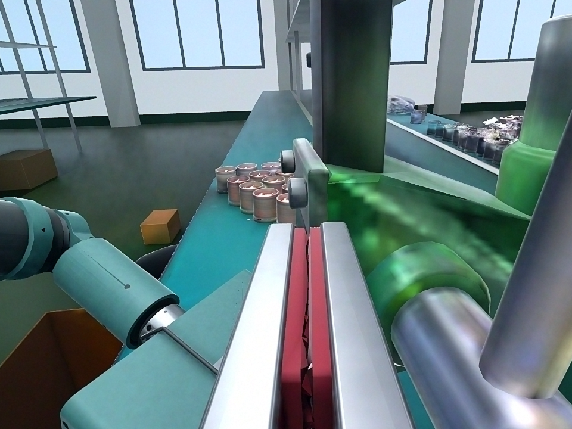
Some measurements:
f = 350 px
**So how far away from us is the can @ 263,205 in this picture in centimetres?**
76.0 centimetres.

**Camera distance of the point at 98,371 in centimetres?**
93.4 centimetres.

**Looking at this photo, what's the depth of the point at 423,181 in centimetres?**
12.9 centimetres.

**What's the depth to the point at 112,326 in centimetres?**
25.3 centimetres.

**Which of these two is further from the camera: the point at 110,407, the point at 482,312?**
The point at 110,407.

**distance from the point at 81,408 to the can @ 263,205 in centimetres?**
58.4 centimetres.

**Which one is closer to the lens, the point at 81,408 or the point at 283,344, in this image?**
The point at 283,344.

**Please compute the straight-line distance between the point at 98,371 and the point at 112,326. Report lengths in centimetres.**
83.1 centimetres.

